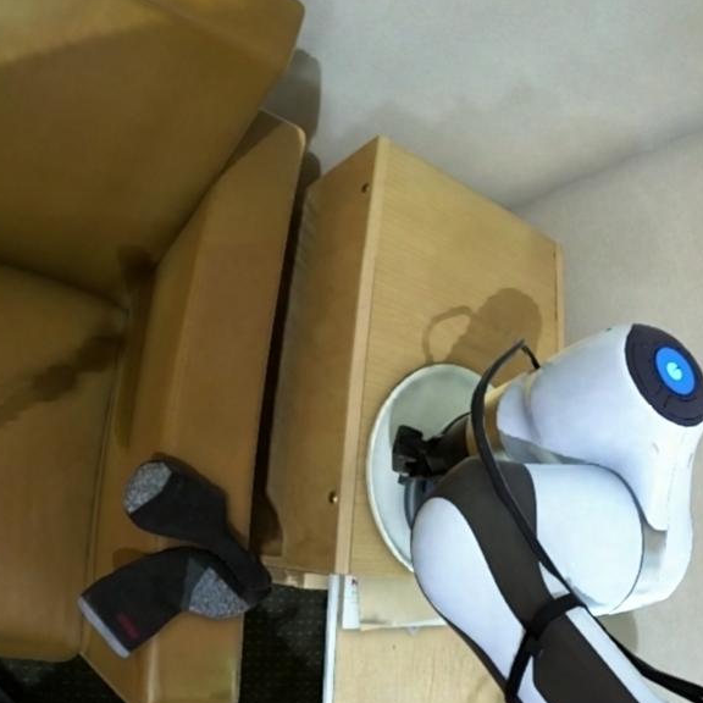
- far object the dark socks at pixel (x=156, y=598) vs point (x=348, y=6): point (x=348, y=6)
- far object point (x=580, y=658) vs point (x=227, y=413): point (x=227, y=413)
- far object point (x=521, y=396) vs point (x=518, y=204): point (x=518, y=204)
